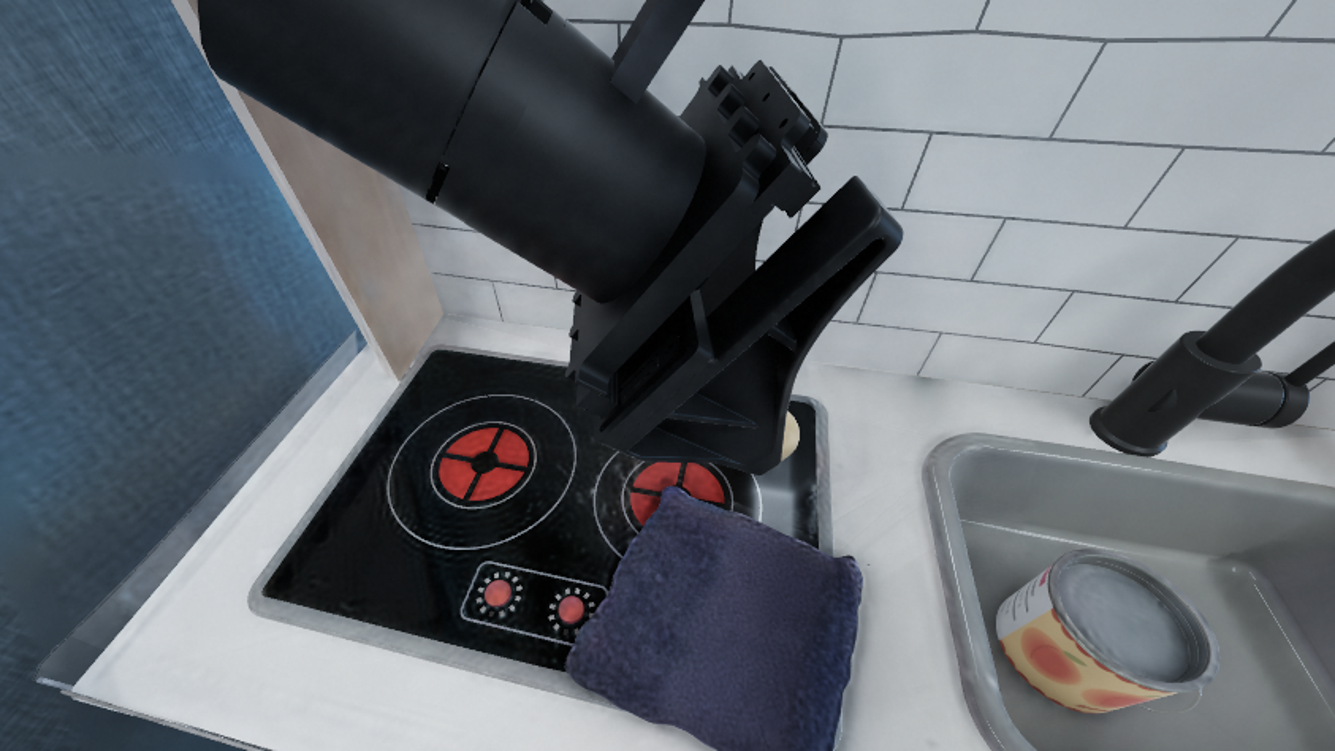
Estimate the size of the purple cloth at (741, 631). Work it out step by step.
Real span ≈ 9.7 cm
Opposite edges: (685, 730), (795, 538)
Span in the image = √((795 - 685)² + (730 - 538)²) = 221 px
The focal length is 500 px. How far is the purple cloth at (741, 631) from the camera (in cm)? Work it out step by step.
Distance = focal length · real span / span in the image = 500 · 9.7 / 221 = 21.9 cm
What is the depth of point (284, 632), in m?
0.228
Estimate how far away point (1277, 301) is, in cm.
21.5
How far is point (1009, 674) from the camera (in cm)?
26.6
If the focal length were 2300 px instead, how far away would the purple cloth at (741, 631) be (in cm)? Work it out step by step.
Distance = focal length · real span / span in the image = 2300 · 9.7 / 221 = 101.0 cm
